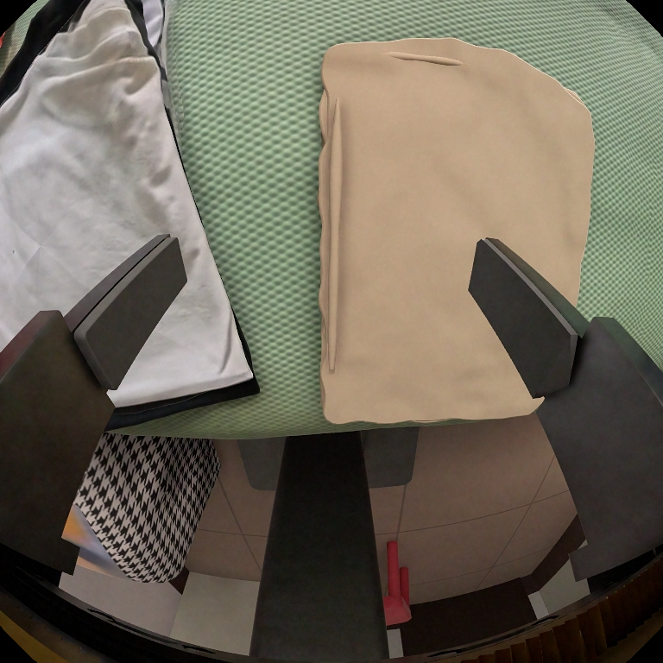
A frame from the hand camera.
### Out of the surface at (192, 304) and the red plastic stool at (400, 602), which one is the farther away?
the red plastic stool at (400, 602)

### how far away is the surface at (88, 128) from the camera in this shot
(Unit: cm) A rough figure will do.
11 cm

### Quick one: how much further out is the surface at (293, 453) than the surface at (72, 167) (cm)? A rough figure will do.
43 cm

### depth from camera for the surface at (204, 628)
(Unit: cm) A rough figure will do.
84 cm

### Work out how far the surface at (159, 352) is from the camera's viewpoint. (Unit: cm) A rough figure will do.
20 cm

